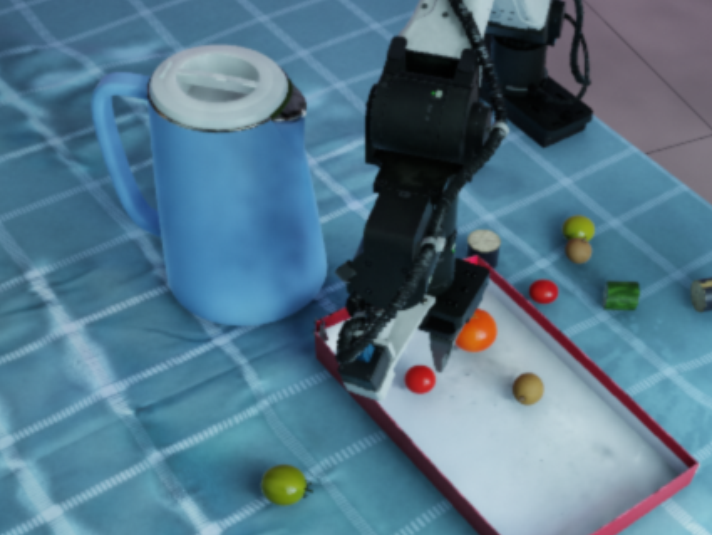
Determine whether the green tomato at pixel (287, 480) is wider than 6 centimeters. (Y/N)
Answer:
N
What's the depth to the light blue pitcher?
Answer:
Maybe 98.8 centimeters.
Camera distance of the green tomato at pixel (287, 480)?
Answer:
Maybe 97.4 centimeters.
